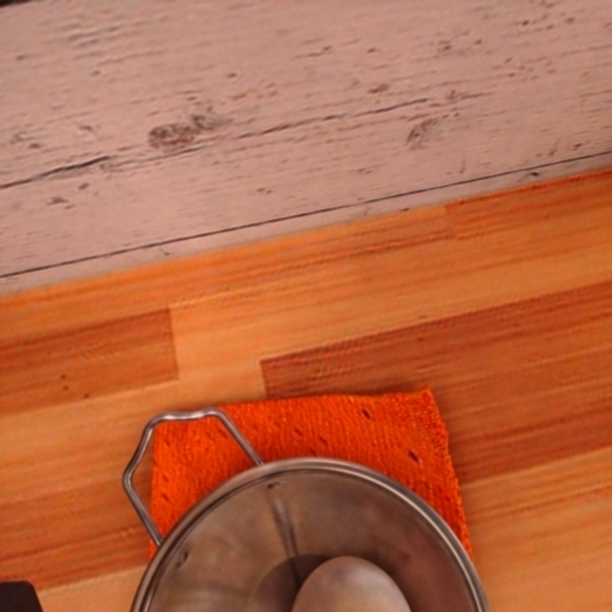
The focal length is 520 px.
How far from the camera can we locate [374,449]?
0.177m

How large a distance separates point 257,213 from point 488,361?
10.2 cm

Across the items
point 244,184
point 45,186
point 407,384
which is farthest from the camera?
point 407,384

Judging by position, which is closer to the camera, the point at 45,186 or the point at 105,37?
the point at 105,37

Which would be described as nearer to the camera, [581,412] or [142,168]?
[142,168]

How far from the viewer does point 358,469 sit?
0.483 ft

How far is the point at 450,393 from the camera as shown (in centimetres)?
19.1

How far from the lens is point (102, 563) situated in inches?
6.81

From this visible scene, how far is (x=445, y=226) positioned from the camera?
0.213 meters

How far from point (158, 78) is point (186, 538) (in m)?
0.120

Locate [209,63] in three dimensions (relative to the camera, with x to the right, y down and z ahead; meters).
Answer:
(-0.023, -0.057, 0.121)

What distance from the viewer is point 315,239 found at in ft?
0.693

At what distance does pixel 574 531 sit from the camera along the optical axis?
17.6cm

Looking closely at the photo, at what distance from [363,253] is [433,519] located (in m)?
0.104

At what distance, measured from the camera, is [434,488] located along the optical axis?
0.558 ft

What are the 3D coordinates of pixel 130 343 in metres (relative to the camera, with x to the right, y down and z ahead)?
(-0.067, 0.014, 0.197)

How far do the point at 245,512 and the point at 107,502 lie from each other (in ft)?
0.178

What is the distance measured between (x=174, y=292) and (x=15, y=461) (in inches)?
3.23

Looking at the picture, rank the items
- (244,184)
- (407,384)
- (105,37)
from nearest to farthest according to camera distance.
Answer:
(105,37)
(244,184)
(407,384)

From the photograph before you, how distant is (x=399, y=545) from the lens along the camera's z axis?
160mm

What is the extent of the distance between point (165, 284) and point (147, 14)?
0.374 feet

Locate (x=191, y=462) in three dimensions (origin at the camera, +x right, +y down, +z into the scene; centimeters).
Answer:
(-3.9, 5.3, 17.6)
